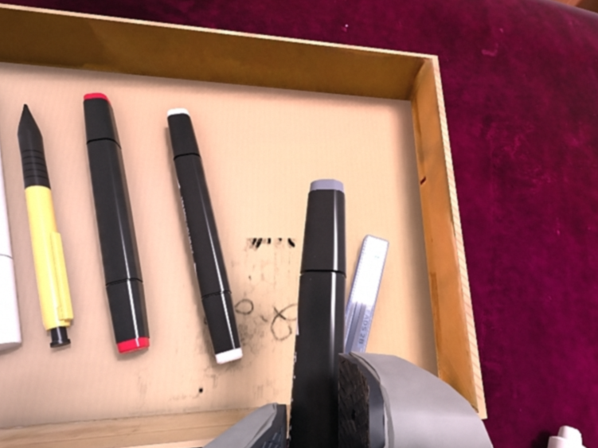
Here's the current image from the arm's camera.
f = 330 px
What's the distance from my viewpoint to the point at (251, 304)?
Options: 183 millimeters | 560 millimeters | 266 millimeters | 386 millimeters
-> 183 millimeters
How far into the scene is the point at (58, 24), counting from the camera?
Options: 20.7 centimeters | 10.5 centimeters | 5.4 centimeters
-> 20.7 centimeters
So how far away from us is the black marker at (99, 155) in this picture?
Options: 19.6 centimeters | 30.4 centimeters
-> 19.6 centimeters
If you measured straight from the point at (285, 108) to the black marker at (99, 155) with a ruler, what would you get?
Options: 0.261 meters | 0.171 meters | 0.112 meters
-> 0.112 meters
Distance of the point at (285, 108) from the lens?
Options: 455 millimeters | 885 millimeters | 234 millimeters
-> 234 millimeters
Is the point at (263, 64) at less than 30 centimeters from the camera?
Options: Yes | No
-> Yes
